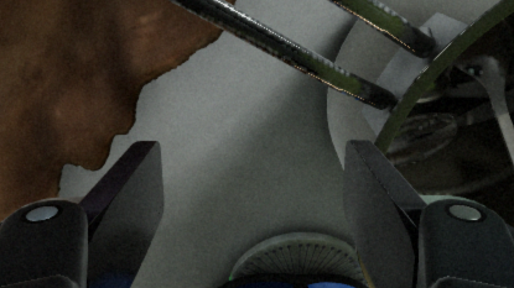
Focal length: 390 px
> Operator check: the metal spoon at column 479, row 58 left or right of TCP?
Right.
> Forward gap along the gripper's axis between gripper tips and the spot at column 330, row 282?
12.8 cm.
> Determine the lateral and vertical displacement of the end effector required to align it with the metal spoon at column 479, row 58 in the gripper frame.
Right 10.3 cm, up 2.2 cm.
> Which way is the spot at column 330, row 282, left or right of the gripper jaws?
Right.
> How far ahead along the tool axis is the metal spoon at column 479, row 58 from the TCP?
8.1 cm.
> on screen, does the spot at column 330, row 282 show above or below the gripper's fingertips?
Below.
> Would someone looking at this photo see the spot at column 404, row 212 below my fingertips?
Yes.
